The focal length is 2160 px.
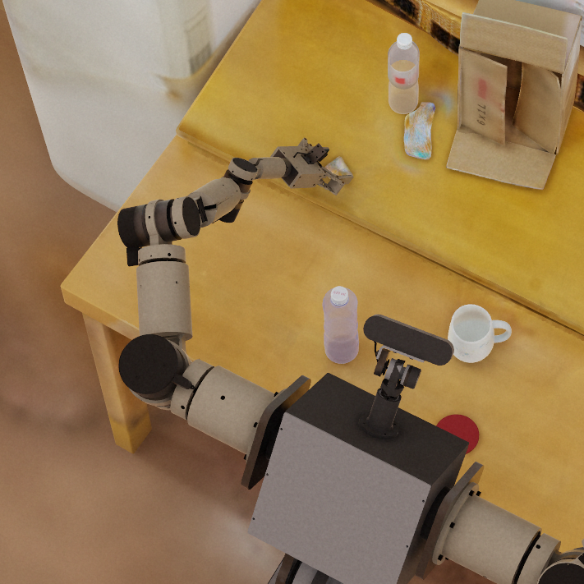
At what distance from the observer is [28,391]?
203.07 inches

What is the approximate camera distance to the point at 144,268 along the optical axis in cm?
396.2

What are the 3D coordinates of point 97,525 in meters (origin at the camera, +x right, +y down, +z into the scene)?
(-0.449, 0.538, 4.981)

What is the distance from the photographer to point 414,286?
4.406 meters

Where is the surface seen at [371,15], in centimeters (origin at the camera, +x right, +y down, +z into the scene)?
(17.3, -60.1, 467.6)

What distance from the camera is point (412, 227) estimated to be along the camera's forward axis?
4.409 metres

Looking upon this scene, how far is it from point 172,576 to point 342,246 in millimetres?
948

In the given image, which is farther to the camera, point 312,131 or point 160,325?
point 312,131

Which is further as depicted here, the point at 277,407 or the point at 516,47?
the point at 516,47

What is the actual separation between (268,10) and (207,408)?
1.222m

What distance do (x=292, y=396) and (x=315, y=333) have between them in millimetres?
597

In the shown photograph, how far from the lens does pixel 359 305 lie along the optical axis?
14.399 feet

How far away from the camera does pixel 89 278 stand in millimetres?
4445

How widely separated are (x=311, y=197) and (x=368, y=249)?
159mm

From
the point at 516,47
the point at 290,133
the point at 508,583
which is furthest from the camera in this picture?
the point at 290,133

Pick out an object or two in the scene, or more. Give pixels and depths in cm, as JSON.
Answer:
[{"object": "white ceramic mug", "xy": [465, 326], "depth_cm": 433.2}, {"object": "clear plastic water bottle", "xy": [337, 324], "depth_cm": 417.5}, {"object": "cardboard box", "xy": [492, 132], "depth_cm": 446.5}]

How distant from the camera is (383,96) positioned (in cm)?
457.1

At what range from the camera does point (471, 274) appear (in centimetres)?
435.2
